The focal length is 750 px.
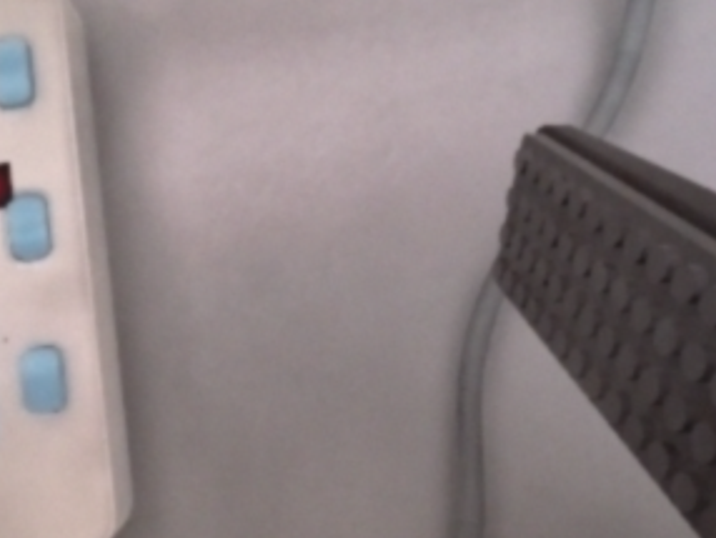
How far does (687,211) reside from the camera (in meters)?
0.073

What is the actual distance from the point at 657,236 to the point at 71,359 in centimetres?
15.7

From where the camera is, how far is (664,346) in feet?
0.225

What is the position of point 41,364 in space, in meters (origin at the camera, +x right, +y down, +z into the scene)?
(-0.084, 0.025, 0.185)

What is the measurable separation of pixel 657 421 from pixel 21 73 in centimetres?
17.9

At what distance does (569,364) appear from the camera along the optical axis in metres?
0.084

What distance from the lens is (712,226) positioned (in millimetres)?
70

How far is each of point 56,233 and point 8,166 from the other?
0.023m

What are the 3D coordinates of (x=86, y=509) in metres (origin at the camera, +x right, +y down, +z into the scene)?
(-0.073, 0.064, 0.186)

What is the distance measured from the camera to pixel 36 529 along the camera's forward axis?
0.603 feet

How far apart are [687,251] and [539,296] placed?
0.027 m

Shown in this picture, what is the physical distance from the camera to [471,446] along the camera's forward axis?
0.220m

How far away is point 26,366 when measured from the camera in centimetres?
18.5

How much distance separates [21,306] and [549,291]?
0.488 feet

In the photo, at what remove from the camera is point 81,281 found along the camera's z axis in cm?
19.1

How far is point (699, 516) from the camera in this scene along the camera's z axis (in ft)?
0.212

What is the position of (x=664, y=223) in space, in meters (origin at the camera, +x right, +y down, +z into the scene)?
(0.025, -0.003, 0.072)
